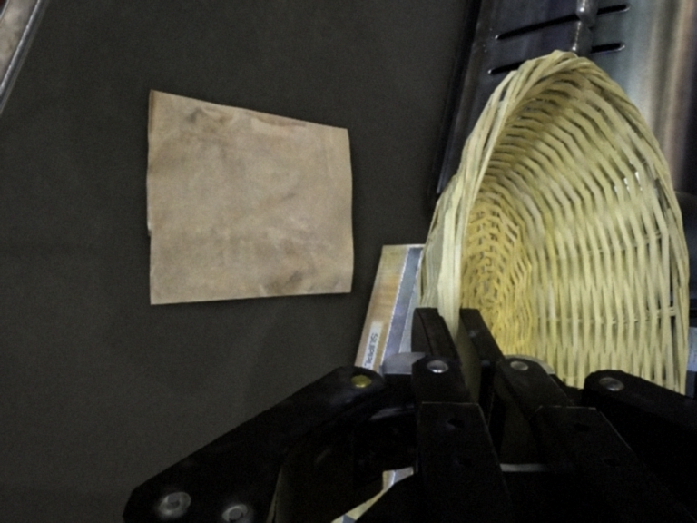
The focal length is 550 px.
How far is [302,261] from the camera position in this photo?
0.397m

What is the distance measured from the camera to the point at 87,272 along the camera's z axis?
30.8 cm

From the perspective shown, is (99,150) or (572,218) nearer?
(572,218)

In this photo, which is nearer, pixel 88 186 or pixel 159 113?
pixel 88 186

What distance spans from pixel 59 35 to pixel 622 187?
11.81 inches

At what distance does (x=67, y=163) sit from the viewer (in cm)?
30.1

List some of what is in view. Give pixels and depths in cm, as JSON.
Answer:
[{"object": "brown paper", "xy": [233, 234], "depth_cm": 36.1}, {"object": "woven basket", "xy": [555, 274], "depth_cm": 26.6}]

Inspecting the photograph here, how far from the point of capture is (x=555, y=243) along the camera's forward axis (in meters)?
0.266

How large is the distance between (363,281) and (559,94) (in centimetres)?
25.6

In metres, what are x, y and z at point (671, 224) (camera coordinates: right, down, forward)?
(0.146, -0.017, 0.247)

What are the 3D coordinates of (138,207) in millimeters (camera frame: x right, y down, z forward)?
(-125, -32, 326)

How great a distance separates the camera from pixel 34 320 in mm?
290

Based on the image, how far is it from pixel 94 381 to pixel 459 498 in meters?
0.284

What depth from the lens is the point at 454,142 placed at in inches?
18.92

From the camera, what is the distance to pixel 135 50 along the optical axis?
1.067 ft

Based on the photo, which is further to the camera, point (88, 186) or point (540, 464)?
point (88, 186)

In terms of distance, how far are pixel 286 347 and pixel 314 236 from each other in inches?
3.27

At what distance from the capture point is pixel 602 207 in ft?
0.832
